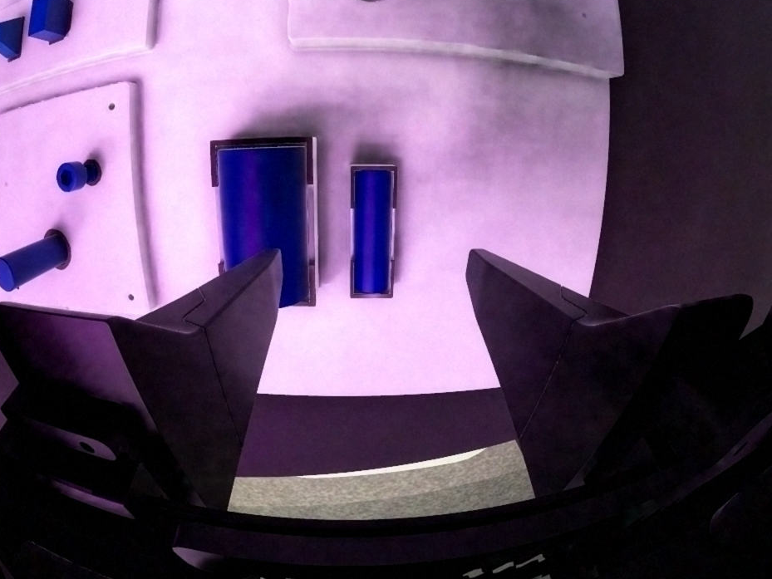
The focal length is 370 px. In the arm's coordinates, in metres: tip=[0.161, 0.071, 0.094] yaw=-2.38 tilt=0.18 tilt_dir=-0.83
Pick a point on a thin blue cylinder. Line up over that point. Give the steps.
Thin blue cylinder: at (366, 219)
Going straight down, the gripper lands at: (369, 237)
Gap right in the image: about -0.002 m
Gap up in the image: about 0.007 m
Image right, in the arm's axes = (cos(yaw), sin(yaw)) = (cos(-2.38), sin(-2.38)) = (-0.724, -0.690)
Image up, in the arm's axes = (-sin(yaw), cos(yaw)) = (0.690, -0.724)
Move = gap right * image right + gap up * image up = -0.002 * (-0.724, -0.690) + 0.007 * (0.690, -0.724) = (0.006, -0.004) m
Target = tip + move = (0.161, 0.071) + (0.006, -0.004) = (0.167, 0.067) m
Distance to move = sqrt(0.006^2 + (-0.004)^2) = 0.007 m
Lined up to begin with (within 0.02 m)? 0.007 < 0.02, so yes
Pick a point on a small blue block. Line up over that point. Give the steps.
Small blue block: at (11, 37)
Going straight down, the gripper lands at: (369, 237)
Gap right in the image: about -0.183 m
Gap up in the image: about 0.107 m
Image right, in the arm's axes = (cos(yaw), sin(yaw)) = (cos(-2.38), sin(-2.38)) = (-0.724, -0.690)
Image up, in the arm's axes = (-sin(yaw), cos(yaw)) = (0.690, -0.724)
Move = gap right * image right + gap up * image up = -0.183 * (-0.724, -0.690) + 0.107 * (0.690, -0.724) = (0.206, 0.049) m
Target = tip + move = (0.161, 0.071) + (0.206, 0.049) = (0.367, 0.120) m
Distance to move = sqrt(0.206^2 + 0.049^2) = 0.212 m
Lined up to begin with (within 0.02 m)? 0.212 >= 0.02, so no
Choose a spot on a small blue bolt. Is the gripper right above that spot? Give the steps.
Small blue bolt: at (76, 173)
Going straight down, the gripper lands at: (369, 237)
Gap right in the image: about -0.122 m
Gap up in the image: about 0.030 m
Image right, in the arm's axes = (cos(yaw), sin(yaw)) = (cos(-2.38), sin(-2.38)) = (-0.724, -0.690)
Image up, in the arm's axes = (-sin(yaw), cos(yaw)) = (0.690, -0.724)
Move = gap right * image right + gap up * image up = -0.122 * (-0.724, -0.690) + 0.030 * (0.690, -0.724) = (0.109, 0.062) m
Target = tip + move = (0.161, 0.071) + (0.109, 0.062) = (0.270, 0.133) m
Distance to move = sqrt(0.109^2 + 0.062^2) = 0.125 m
Lined up (within 0.02 m)? 0.125 >= 0.02, so no
